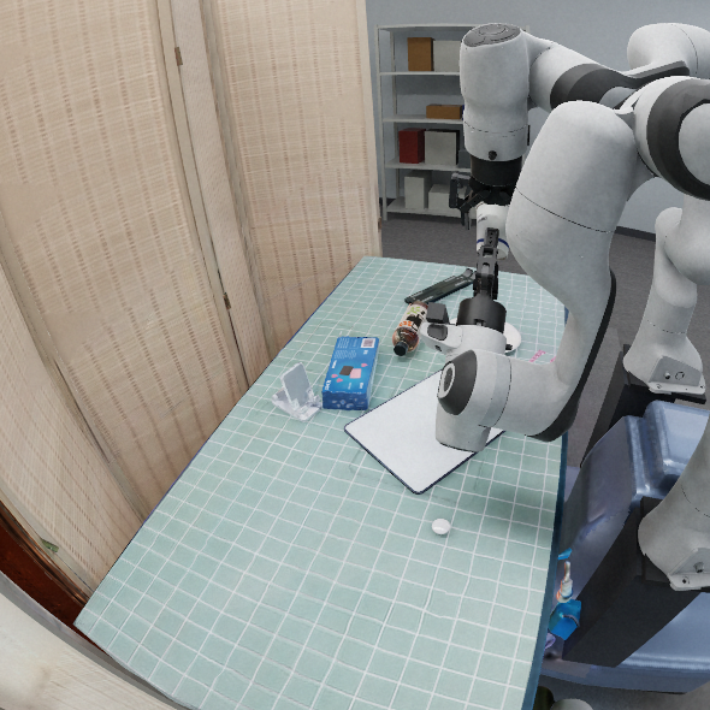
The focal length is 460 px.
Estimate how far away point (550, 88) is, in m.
0.435
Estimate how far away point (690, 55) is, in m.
0.425
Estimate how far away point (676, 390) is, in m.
0.907
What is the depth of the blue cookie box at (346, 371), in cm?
98.0
